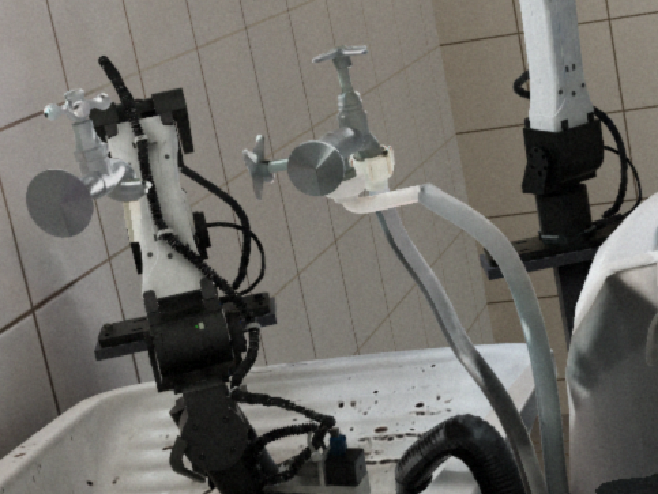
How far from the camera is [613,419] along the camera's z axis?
1.22m

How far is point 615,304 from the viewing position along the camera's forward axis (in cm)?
121.2

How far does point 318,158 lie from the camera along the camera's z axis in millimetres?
1175

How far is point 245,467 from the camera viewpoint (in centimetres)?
147.6

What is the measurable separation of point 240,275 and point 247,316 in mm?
463

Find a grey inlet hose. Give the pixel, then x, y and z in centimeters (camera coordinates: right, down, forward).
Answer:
(425, 193), at (7.3, -4.0, 123.6)

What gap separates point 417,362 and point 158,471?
29.0 cm

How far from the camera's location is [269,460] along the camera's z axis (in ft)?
4.90

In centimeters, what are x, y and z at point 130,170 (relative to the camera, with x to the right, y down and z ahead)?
(-16.1, -6.2, 134.5)

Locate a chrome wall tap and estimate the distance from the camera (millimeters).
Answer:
[52,202], 1250 millimeters

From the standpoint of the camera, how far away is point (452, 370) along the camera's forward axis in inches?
65.61

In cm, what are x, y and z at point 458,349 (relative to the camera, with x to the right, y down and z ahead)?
(10.3, 8.2, 129.7)

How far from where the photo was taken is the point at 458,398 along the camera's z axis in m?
1.64

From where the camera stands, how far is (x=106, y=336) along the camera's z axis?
74.63 inches
